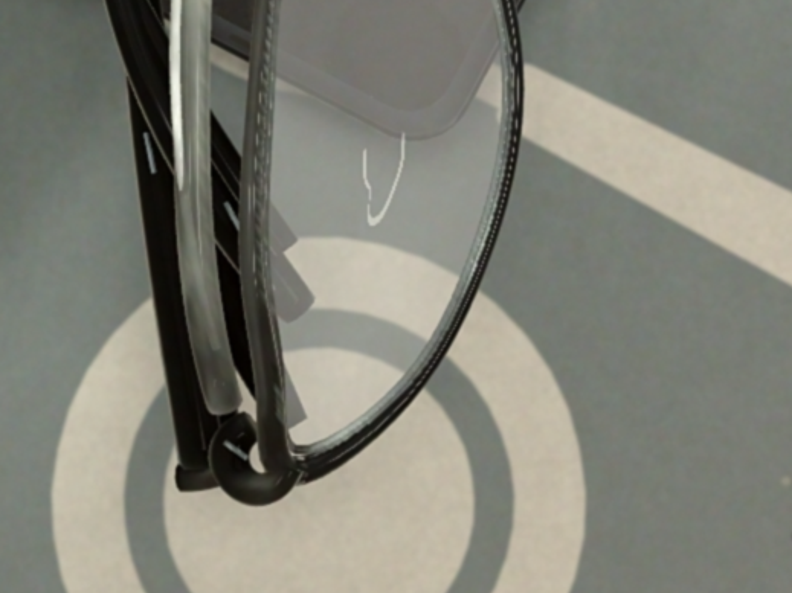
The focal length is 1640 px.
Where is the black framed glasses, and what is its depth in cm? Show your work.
Position in the image: (318, 220)
Opposite edges: (128, 115), (523, 54)
Apparent size = √((523 - 128)² + (115 - 54)²) = 400 px
Actual size ≈ 4.1 cm
Depth = focal length × actual size / apparent size = 1640 × 4.1 / 400 = 16.8 cm
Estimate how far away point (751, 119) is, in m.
0.228
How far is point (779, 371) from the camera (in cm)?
22.8
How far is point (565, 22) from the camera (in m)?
0.228
